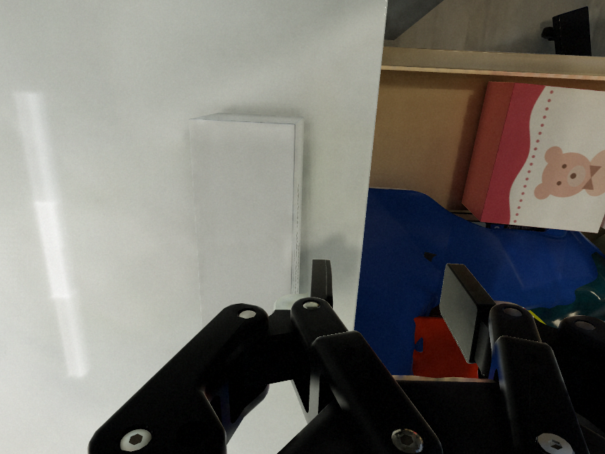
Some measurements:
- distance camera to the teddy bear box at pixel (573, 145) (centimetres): 38.0
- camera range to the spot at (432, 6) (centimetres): 53.6
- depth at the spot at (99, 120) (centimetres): 28.0
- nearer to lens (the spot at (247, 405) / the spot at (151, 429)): spot at (151, 429)
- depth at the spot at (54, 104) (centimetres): 27.9
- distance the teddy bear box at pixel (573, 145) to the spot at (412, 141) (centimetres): 15.1
